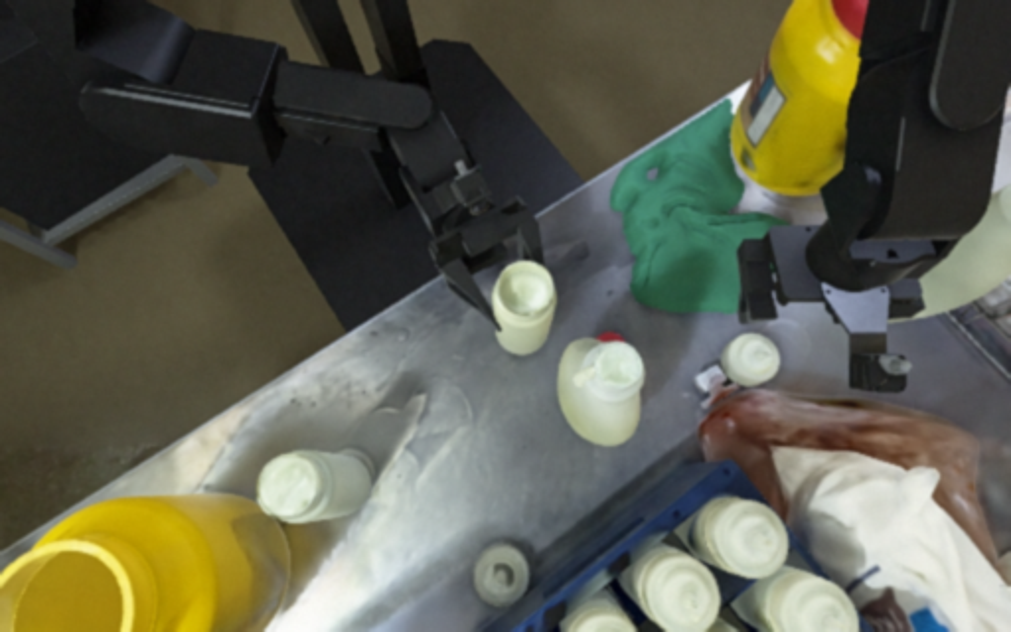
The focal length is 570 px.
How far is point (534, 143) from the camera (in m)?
1.275
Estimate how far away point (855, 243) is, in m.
0.380
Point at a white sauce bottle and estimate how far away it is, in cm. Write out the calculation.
Pixel: (692, 597)
Edge pixels: (648, 616), (701, 562)
Apparent size = sqrt((701 - 648)^2 + (616 - 562)^2) = 76 px
Real size ≈ 5.5 cm
Depth = focal length * real size / apparent size = 570 * 5.5 / 76 = 41.2 cm
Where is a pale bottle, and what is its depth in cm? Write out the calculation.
Pixel: (528, 307)
Edge pixels: (493, 308), (554, 308)
Apparent size = 554 - 493 = 61 px
Real size ≈ 5.5 cm
Depth = focal length * real size / apparent size = 570 * 5.5 / 61 = 51.4 cm
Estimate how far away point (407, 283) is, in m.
1.191
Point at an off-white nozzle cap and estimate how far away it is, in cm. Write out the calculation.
Pixel: (498, 585)
Edge pixels: (473, 574), (528, 574)
Apparent size = 528 - 473 = 55 px
Real size ≈ 5.4 cm
Depth = focal length * real size / apparent size = 570 * 5.4 / 55 = 56.0 cm
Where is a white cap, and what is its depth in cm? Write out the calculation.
Pixel: (751, 358)
Edge pixels: (738, 337), (761, 383)
Apparent size = sqrt((761 - 738)^2 + (383 - 337)^2) = 51 px
Real size ≈ 5.2 cm
Depth = focal length * real size / apparent size = 570 * 5.2 / 51 = 58.1 cm
